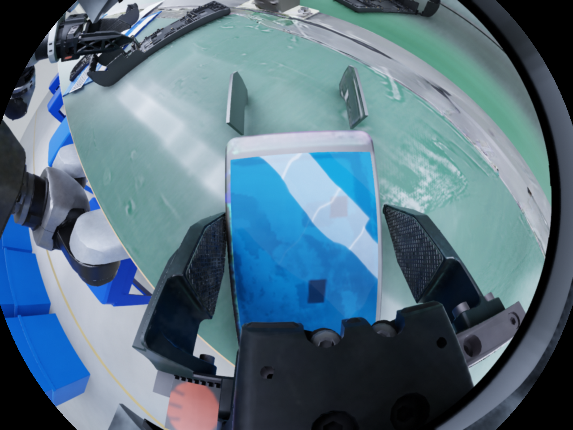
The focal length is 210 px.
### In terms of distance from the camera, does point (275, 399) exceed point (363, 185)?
No

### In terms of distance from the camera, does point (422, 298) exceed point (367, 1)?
No

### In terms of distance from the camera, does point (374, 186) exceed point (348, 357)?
Yes

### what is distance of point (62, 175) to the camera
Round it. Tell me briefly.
Measured from the camera, point (62, 175) is 21 cm away.

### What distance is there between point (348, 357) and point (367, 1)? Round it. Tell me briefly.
Going straight from point (348, 357) to point (367, 1) covers 41 cm.

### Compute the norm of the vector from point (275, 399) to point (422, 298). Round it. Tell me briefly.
Between point (275, 399) and point (422, 298), the distance is 8 cm.

